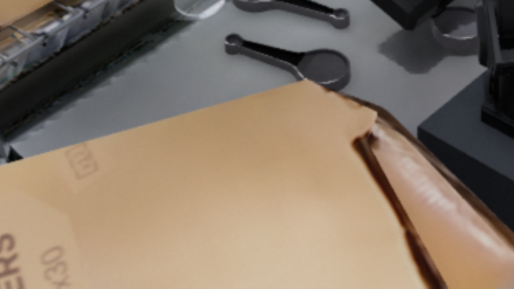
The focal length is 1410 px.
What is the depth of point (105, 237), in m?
1.000
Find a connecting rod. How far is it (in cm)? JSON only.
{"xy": [330, 70], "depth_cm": 144.2}
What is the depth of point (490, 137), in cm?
122.5
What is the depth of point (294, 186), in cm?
102.4
